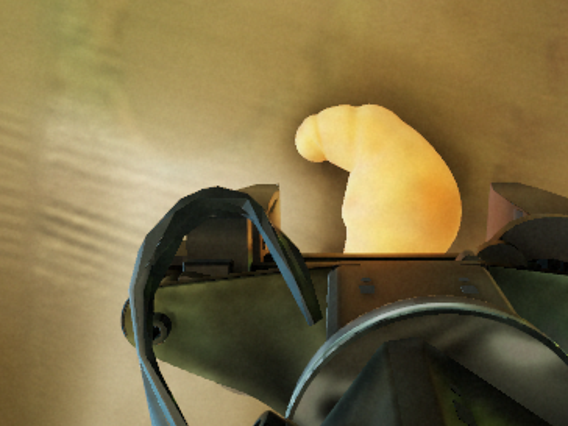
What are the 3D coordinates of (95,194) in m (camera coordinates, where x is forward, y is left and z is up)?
(0.238, 0.058, 0.006)

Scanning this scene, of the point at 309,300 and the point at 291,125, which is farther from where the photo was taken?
the point at 291,125

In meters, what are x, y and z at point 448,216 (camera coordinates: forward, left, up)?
(0.209, -0.046, -0.001)

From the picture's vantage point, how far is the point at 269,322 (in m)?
0.136

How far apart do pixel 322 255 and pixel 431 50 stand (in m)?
0.090

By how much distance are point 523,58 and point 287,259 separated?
0.146m

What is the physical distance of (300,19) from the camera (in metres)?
0.221

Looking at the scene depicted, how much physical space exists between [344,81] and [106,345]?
0.113m

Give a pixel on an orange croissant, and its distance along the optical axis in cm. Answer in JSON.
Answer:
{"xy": [379, 216], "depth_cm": 20.7}

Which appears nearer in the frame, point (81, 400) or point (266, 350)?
point (266, 350)

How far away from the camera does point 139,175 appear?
23.6 cm

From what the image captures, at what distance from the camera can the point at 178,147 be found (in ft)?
0.764

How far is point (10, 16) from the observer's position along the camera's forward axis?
0.749 feet

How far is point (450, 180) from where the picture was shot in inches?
8.33

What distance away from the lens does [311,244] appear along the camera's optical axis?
0.236 meters

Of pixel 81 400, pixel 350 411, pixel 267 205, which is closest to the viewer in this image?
pixel 350 411

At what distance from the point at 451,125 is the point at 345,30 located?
1.67 inches

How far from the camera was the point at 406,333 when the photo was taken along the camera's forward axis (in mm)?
87
